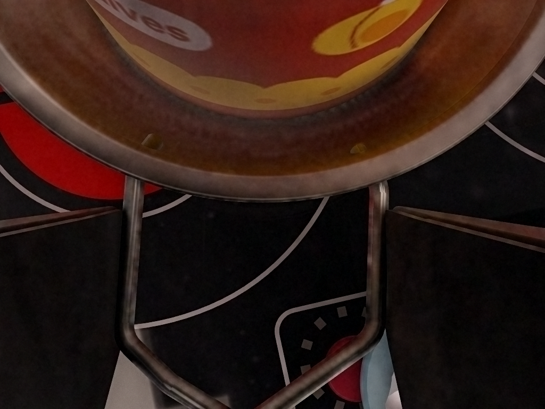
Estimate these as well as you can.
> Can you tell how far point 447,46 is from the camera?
Approximately 10.5 cm.
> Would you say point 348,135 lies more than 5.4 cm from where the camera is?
yes
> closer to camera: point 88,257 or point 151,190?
Pretty sure it's point 88,257.
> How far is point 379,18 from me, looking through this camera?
6.7 cm.
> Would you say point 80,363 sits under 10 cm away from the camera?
yes
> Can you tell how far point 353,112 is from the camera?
About 10.7 cm.
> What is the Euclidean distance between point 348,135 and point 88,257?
Roughly 4.9 cm.
